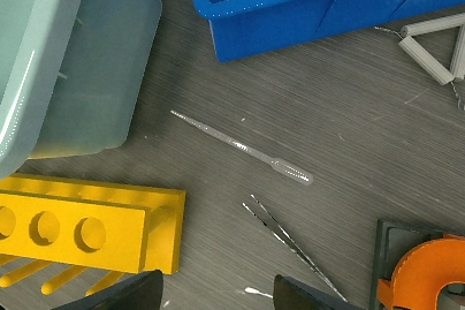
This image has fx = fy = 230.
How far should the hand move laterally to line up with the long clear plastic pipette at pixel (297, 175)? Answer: 7.3 centimeters to the right
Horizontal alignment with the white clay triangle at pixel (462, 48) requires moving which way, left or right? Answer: right
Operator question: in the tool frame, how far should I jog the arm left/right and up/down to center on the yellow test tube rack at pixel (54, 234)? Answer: 16.1 centimeters to the left / 9.6 centimeters down
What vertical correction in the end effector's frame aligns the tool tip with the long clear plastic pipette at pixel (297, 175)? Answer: 3.3 centimeters down
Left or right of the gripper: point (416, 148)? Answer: right
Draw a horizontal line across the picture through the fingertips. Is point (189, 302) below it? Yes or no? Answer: yes
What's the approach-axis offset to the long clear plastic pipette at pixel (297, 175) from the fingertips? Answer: 12.5 centimeters
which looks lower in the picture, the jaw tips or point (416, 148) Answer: the jaw tips
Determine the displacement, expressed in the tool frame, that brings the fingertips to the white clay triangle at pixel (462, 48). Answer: 22.4 centimeters to the right / 7.5 centimeters up / 16.5 centimeters forward
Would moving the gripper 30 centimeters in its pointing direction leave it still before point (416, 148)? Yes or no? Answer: no
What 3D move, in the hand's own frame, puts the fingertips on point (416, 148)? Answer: 18.5 centimeters to the right / 1.1 centimeters down / 13.8 centimeters forward
